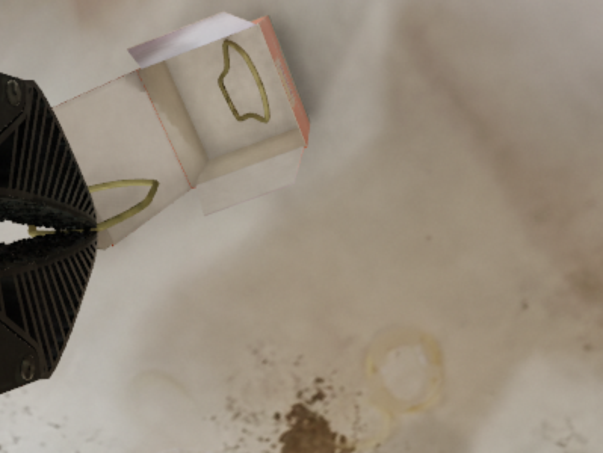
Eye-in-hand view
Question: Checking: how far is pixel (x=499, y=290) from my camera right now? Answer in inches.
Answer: 13.8in

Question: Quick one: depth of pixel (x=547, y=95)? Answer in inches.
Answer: 12.5in

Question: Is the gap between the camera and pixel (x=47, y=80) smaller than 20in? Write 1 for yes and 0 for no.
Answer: 1

